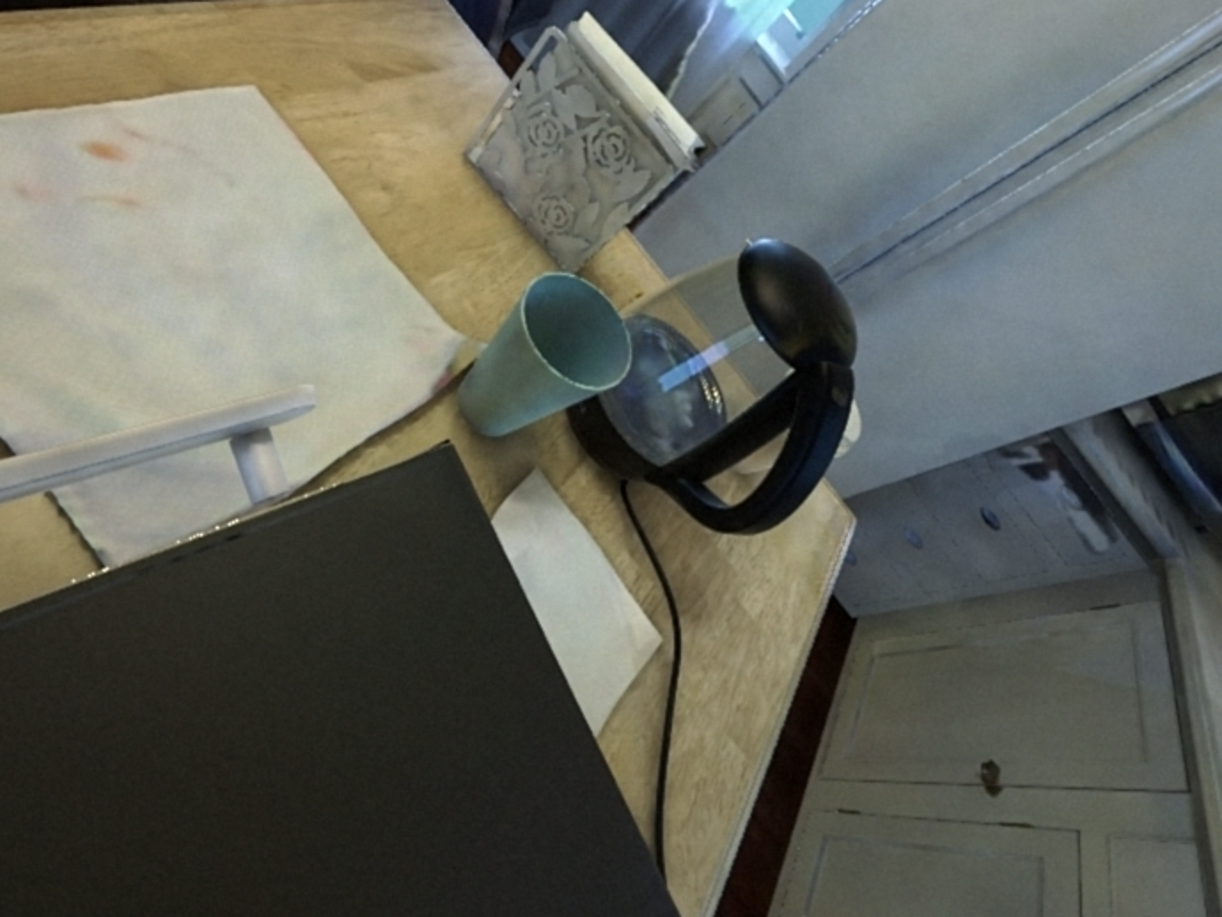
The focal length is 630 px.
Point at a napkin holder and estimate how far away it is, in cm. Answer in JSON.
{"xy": [635, 181], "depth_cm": 54.4}
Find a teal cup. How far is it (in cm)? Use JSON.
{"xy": [509, 378], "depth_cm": 42.2}
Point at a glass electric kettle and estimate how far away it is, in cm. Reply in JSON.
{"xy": [761, 353], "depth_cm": 42.2}
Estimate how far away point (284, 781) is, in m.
0.167
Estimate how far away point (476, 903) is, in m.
0.181
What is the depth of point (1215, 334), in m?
1.124
